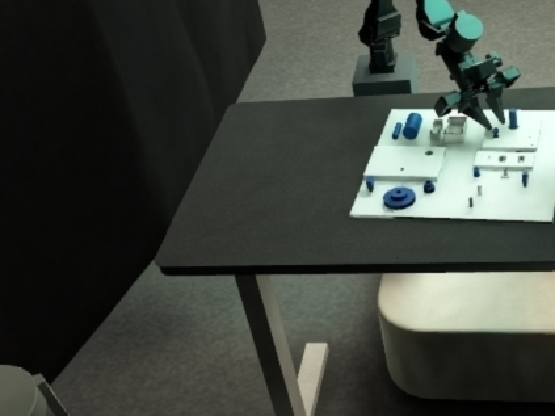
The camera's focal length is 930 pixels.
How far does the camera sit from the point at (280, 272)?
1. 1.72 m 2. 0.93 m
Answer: 1. 1.72 m
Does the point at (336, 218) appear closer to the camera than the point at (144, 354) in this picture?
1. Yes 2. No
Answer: 1. Yes
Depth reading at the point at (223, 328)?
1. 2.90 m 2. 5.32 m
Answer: 1. 2.90 m
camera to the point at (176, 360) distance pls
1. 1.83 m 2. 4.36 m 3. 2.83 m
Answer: 3. 2.83 m
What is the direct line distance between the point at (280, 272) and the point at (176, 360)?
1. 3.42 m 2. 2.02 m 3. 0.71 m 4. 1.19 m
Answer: 4. 1.19 m
